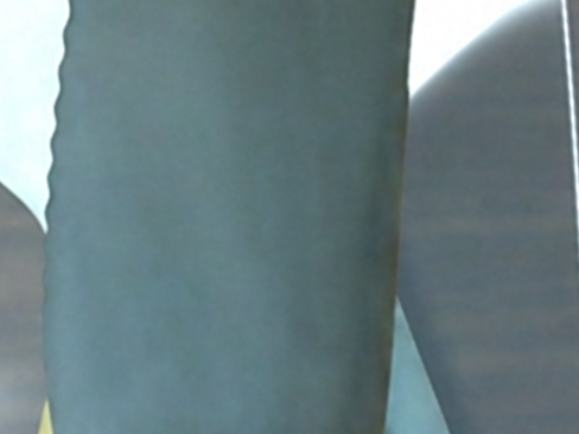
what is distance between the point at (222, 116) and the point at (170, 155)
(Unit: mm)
About 4 mm.

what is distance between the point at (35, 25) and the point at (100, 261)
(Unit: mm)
About 157 mm.

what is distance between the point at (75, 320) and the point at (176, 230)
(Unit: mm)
About 9 mm.

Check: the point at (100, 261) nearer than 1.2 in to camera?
No.

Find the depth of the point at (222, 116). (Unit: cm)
About 7.4 cm.

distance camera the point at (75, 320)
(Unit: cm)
About 7.9 cm.

